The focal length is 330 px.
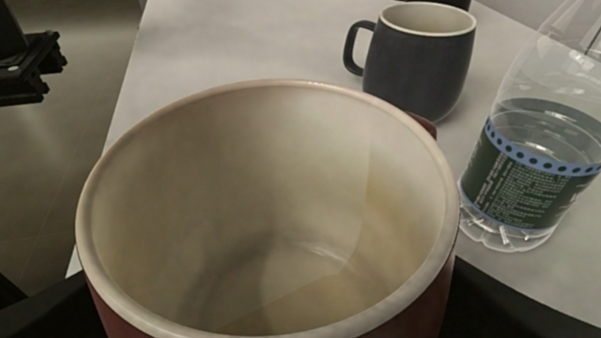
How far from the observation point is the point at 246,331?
12.8 centimetres

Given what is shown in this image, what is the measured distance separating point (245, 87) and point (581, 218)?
0.856 ft

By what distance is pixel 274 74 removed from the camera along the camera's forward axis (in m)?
0.395

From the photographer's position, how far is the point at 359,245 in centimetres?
14.1

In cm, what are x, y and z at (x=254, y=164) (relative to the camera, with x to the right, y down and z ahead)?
(-1.8, -0.2, 12.7)

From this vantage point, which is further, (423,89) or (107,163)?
(423,89)

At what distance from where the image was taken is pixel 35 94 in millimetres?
360

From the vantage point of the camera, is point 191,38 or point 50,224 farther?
point 50,224

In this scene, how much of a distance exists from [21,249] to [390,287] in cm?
137.2

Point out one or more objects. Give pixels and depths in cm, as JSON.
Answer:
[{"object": "dark blue mug", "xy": [407, 51], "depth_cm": 26.7}, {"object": "red mug", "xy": [331, 239], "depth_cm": 15.0}]

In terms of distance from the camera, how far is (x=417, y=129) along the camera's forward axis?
8.1 centimetres

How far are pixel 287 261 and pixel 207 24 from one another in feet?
1.554

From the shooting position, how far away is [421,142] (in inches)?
3.17

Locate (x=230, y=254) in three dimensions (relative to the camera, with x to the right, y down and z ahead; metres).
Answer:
(-0.031, 0.038, 0.148)

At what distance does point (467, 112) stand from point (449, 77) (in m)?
0.078

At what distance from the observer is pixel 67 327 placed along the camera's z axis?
7.6 centimetres

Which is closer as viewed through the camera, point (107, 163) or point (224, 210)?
point (107, 163)

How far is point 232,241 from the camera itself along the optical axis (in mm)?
147
